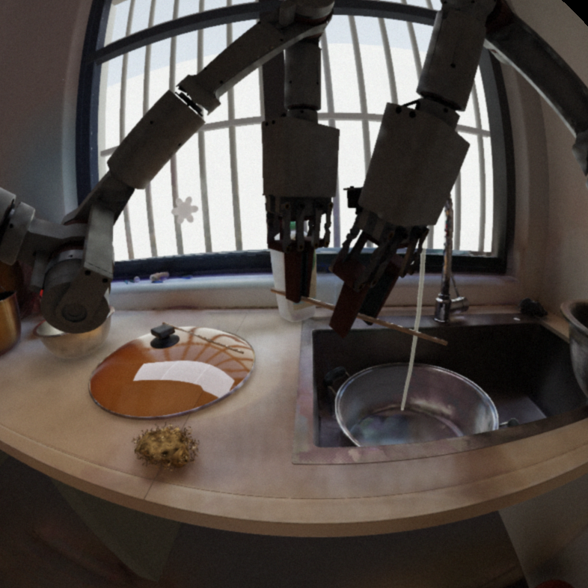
Query: Guess how far the brown glass pot lid at <175, 389> is from the lens. Use a full sentence.
Result: The depth of the brown glass pot lid at <175, 389> is 37.1 cm.
Query: Tell me how far into the scene the surface at <299, 32> sits, measured from the camera. Use a full sentence.
Result: Looking through the camera, the surface at <299, 32> is about 20.1 cm away.
Query: If you stretched a string from the window at <93, 120> straight to the metal tap at <442, 312>, how long would it be? Use a full sentence.
Result: The straight-line distance between the window at <93, 120> and the metal tap at <442, 312> is 126.3 cm.
Query: Please tell me the depth of the surface at <283, 220> as seen from the camera. Tell me briefly.
Result: The camera depth at the surface at <283, 220> is 28.7 cm.
Query: Of the window at <93, 120> and the metal tap at <442, 312>, which has the smaller depth? Use a full sentence.
Result: Of the window at <93, 120> and the metal tap at <442, 312>, nearest the camera position is the metal tap.
Query: need distance the brown glass pot lid at <175, 389> to the surface at <68, 279>
Use a full sentence.
Result: Measured point to point, the brown glass pot lid at <175, 389> and the surface at <68, 279> are 24.1 cm apart.
Query: Which one's further back, the surface at <124, 133> or the surface at <68, 279>? Use a full sentence.
Result: Depth comparison of the surface at <124, 133> and the surface at <68, 279>: the farther is the surface at <124, 133>.
Query: Please tell me the depth of the surface at <421, 438> as seen from the camera. Use a full sentence.
Result: Along the camera's viewing axis, the surface at <421, 438> is 52.4 cm out.
